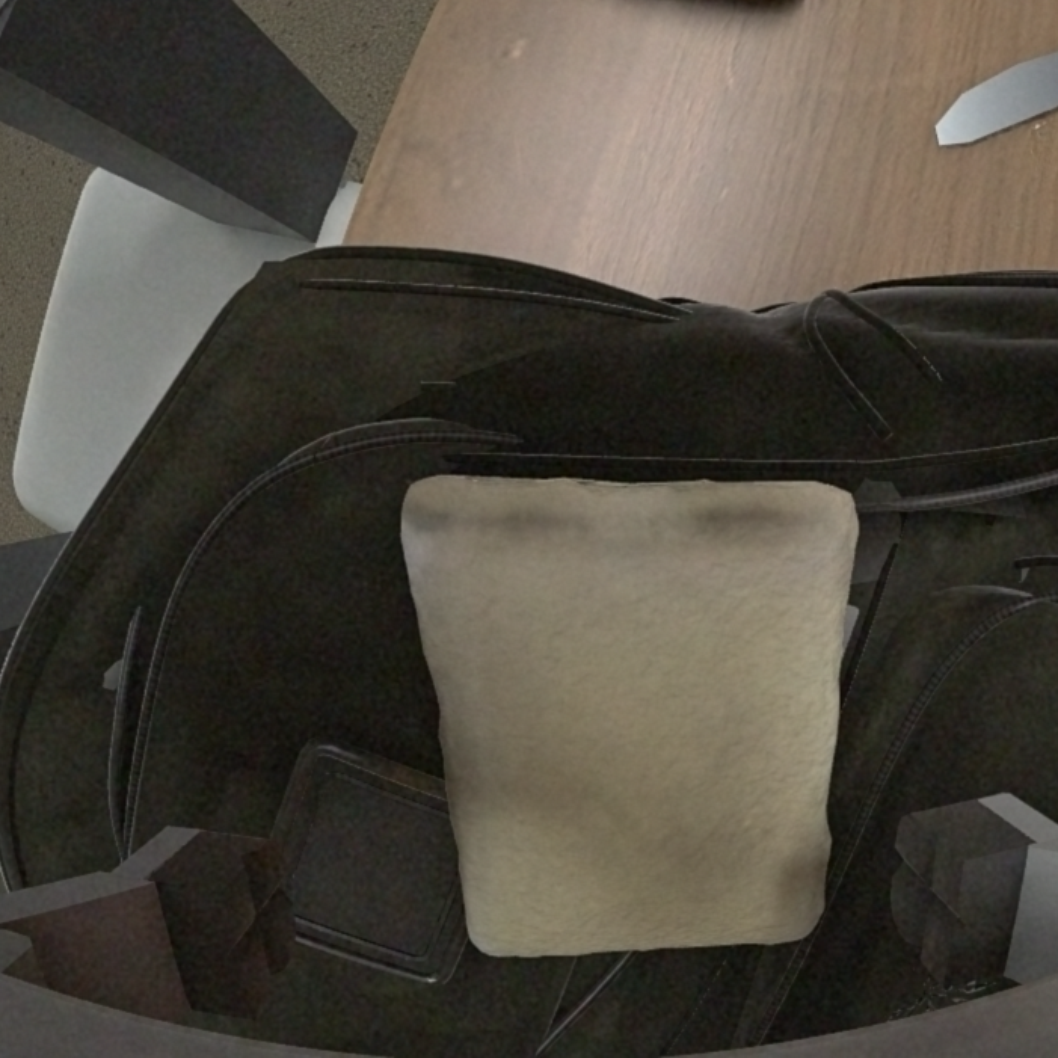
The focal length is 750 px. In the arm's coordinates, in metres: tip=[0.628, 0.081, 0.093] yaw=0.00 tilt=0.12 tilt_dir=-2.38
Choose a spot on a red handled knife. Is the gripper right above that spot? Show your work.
Red handled knife: at (1024, 101)
Where the gripper would land: (606, 737)
Offset right in the image ≈ 0.173 m
Offset up in the image ≈ 0.189 m
Image right, in the arm's axes = (cos(yaw), sin(yaw)) = (cos(0.00), sin(0.00)) = (1.000, 0.000)
Image up, in the arm's axes = (-sin(yaw), cos(yaw)) = (0.000, 1.000)
Move = offset right × image right + offset up × image up = 0.173 × (1.000, 0.000) + 0.189 × (0.000, 1.000) = (0.173, 0.189) m
Target = tip + move = (0.628, 0.081) + (0.173, 0.189) = (0.801, 0.270) m
Distance to move = √(0.173² + 0.189²) = 0.256 m
Lined up (within 0.02 m)? 0.256 ≥ 0.02, so no
